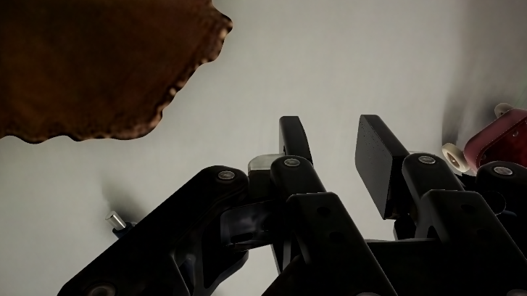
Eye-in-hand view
Q1. Quick check: fingertips to the surface at (296, 47), along the approach axis, how far? Answer in a sentence.
A1. In the gripper's forward direction, the gap from the tips to the surface at (296, 47) measures 9.5 cm.

Q2. how far is the surface at (56, 281) off the gripper centerline, left or right? Answer in a sentence.
A2. The arm's lateral step to align the jaws with the surface at (56, 281) is 14.3 cm to the left.

Q3. Would a 3 cm advance of the TCP along its approach vector fall short of the surface at (56, 281)? Answer yes or no.
A3. Yes

